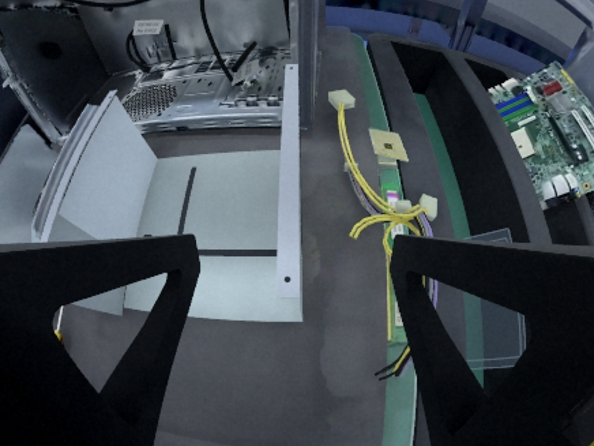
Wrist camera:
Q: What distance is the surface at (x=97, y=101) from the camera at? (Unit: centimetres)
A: 27.1 cm
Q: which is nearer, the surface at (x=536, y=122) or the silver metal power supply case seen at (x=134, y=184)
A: the silver metal power supply case seen at (x=134, y=184)
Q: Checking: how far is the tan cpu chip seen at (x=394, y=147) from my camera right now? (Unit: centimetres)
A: 22.3 cm
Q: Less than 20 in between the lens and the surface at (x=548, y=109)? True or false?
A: true
